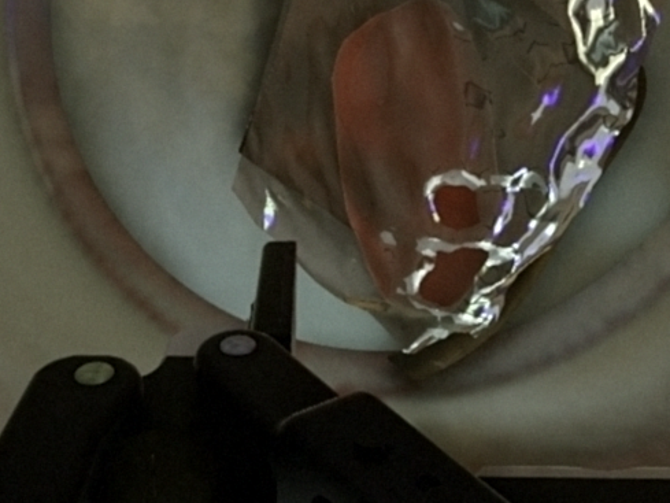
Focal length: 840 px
For the spot at (x=0, y=117) versus the spot at (x=443, y=428), closer to the camera is the spot at (x=0, y=117).
For the spot at (x=307, y=339) versus the spot at (x=132, y=106), closer to the camera is the spot at (x=132, y=106).
The distance of the spot at (x=47, y=159) from the spot at (x=50, y=133) is about 7 millimeters.
The spot at (x=50, y=133) has a depth from the camera of 217 millimeters.
From the lens, the spot at (x=122, y=126) is about 221 millimeters away.
The estimated depth of the spot at (x=47, y=159) from the camera is 218 millimeters.
The direct distance between the spot at (x=132, y=106) and the spot at (x=0, y=117) works out to 33 millimeters.
